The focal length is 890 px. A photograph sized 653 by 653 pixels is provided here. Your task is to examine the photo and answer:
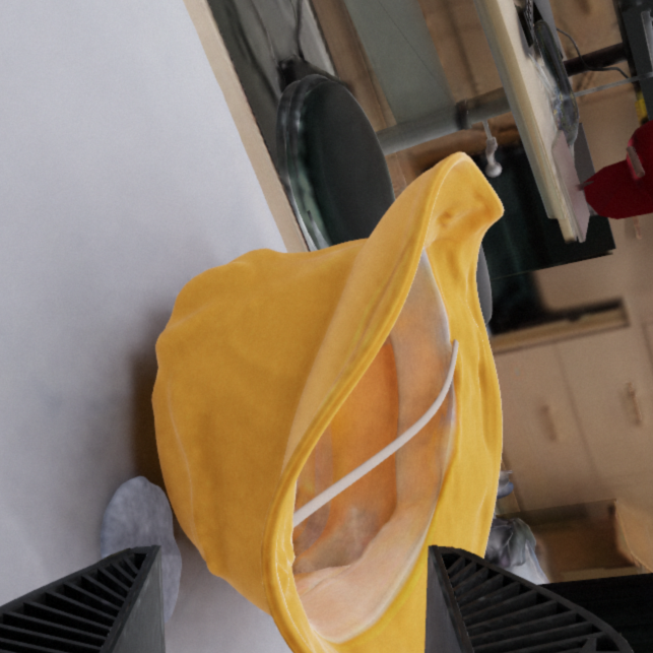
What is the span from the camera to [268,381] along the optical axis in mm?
251

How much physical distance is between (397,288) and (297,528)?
0.178m

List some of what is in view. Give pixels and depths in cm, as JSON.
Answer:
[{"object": "yellow bucket hat", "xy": [361, 415], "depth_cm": 39.8}]

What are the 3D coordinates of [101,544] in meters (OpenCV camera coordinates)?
(-0.068, 0.066, 0.267)

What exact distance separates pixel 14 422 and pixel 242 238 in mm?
173

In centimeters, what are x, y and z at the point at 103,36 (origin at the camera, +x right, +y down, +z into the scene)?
(-8.3, -10.8, 32.9)

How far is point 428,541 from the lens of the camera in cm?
33.8

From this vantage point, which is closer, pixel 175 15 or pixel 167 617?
pixel 167 617

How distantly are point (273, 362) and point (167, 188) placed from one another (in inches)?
4.85

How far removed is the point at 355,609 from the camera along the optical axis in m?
0.299

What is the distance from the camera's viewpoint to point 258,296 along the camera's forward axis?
0.906 feet

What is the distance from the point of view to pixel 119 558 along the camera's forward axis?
6.23 inches

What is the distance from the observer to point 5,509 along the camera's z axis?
0.236 m

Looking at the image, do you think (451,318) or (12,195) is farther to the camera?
(451,318)

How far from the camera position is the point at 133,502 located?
0.280 metres

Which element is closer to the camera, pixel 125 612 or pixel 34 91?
pixel 125 612

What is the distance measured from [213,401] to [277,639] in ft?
0.453

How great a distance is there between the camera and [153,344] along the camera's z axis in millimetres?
316
